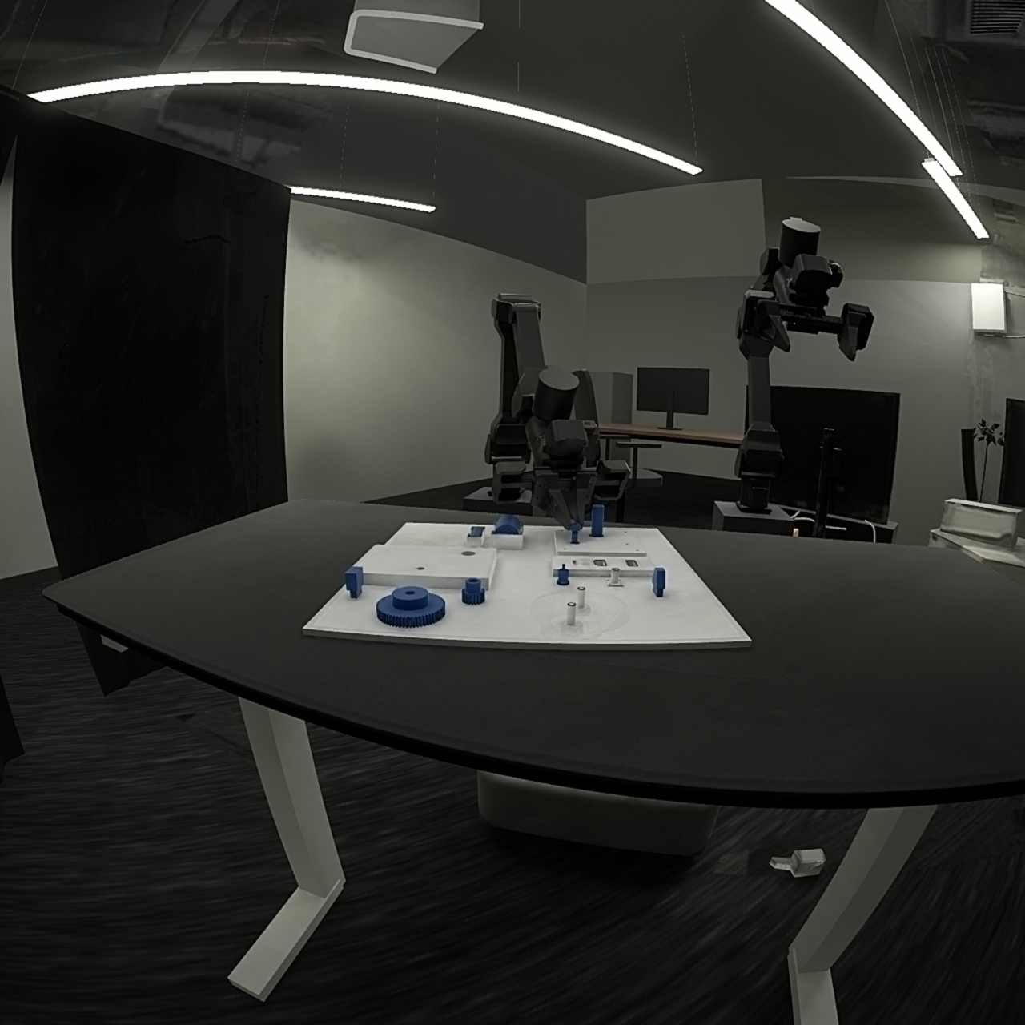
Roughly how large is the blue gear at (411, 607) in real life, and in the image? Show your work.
Physical size ≈ 6.1 cm
Opposite edges: (376, 607), (445, 607)
Size in the image = 445 - 376 = 69 px
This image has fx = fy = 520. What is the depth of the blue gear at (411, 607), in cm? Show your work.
Depth = focal length × physical size / size in the image = 520 × 6.1 / 69 = 46.0 cm
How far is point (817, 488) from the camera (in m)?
1.541
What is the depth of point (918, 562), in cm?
60.7
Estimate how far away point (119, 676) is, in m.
1.412
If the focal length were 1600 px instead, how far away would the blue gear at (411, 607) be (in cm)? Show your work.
Depth = focal length × physical size / size in the image = 1600 × 6.1 / 69 = 141.4 cm
